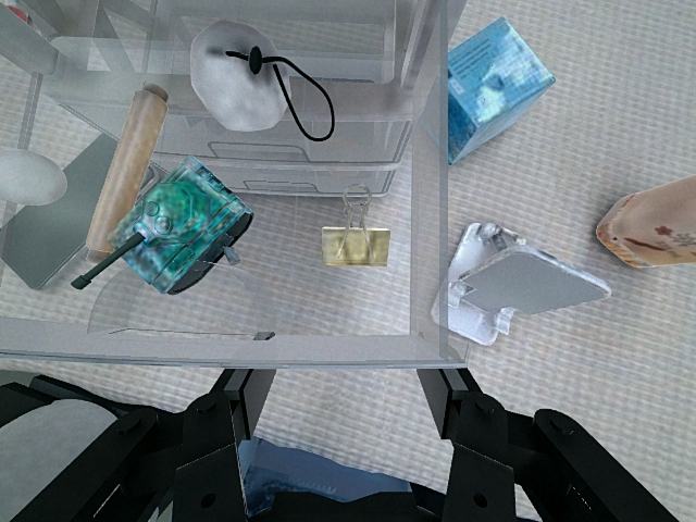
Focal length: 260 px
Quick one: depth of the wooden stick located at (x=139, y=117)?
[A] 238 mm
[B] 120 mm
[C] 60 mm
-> [B] 120 mm
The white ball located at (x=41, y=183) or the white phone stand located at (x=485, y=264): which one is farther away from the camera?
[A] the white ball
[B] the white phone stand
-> [B] the white phone stand
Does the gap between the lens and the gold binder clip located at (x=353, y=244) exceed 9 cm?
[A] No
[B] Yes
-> [B] Yes
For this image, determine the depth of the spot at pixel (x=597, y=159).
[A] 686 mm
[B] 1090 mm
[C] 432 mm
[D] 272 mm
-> [D] 272 mm
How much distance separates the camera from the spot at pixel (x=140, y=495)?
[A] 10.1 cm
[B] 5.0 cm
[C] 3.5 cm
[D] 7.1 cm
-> [D] 7.1 cm
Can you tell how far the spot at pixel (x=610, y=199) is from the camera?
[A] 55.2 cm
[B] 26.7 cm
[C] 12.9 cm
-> [B] 26.7 cm
